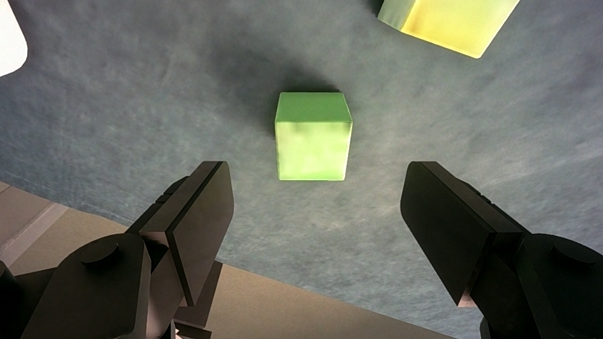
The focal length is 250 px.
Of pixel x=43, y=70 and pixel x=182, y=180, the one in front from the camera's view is pixel x=182, y=180.
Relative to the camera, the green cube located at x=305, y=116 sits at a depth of 0.112 metres.
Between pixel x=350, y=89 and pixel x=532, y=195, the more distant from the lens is pixel x=532, y=195.
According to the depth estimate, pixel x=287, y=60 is 0.126 metres from the camera.
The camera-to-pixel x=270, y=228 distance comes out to 0.209 metres.
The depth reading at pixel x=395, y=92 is 0.137 metres.
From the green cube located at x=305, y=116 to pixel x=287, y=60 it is 0.036 metres.
